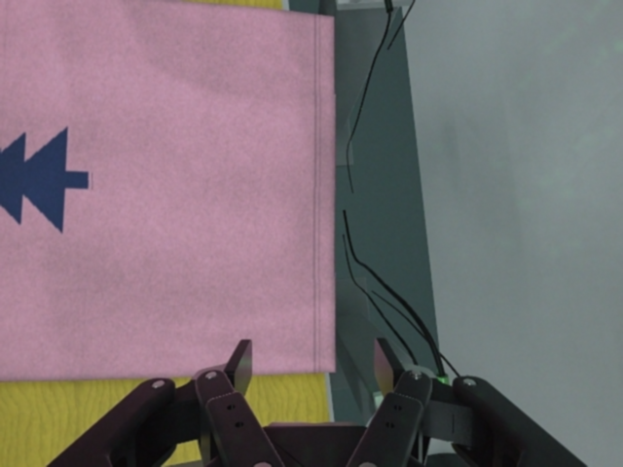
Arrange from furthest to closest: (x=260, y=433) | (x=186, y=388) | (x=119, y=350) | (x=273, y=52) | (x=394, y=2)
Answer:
(x=394, y=2)
(x=273, y=52)
(x=119, y=350)
(x=186, y=388)
(x=260, y=433)

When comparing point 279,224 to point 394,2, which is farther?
point 394,2

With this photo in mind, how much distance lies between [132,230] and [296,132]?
0.162m

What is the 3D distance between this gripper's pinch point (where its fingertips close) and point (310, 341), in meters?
0.091

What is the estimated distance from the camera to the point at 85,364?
24.1 centimetres

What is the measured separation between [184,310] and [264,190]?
122mm

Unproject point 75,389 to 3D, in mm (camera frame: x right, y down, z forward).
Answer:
(-193, 128, 244)

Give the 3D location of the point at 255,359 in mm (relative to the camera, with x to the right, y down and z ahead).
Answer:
(-48, 107, 254)

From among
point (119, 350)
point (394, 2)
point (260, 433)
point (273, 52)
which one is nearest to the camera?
point (260, 433)

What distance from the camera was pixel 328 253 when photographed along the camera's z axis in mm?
264

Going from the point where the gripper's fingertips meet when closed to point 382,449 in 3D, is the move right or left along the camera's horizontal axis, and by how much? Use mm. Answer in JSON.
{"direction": "right", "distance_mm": 17}

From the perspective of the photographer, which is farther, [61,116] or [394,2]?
[394,2]

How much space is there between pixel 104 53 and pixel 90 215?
0.139 metres

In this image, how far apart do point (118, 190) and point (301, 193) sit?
15.3 cm

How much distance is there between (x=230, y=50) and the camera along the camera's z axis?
263mm

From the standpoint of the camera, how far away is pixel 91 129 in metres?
0.250

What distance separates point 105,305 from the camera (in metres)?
0.245

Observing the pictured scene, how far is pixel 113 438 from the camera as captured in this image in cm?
8.6

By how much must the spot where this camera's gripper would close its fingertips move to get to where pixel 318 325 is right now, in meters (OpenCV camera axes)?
(0.005, 0.013, 0.088)

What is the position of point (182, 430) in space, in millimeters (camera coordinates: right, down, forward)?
(-48, 74, 112)

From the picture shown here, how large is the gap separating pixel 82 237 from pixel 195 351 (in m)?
0.132

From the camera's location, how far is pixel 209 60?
0.261m

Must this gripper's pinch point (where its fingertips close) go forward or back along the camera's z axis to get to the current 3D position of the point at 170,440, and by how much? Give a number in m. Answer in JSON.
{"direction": "back", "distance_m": 0.061}

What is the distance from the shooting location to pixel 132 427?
9.4 cm

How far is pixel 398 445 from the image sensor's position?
0.078m

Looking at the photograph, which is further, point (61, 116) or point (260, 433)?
point (61, 116)
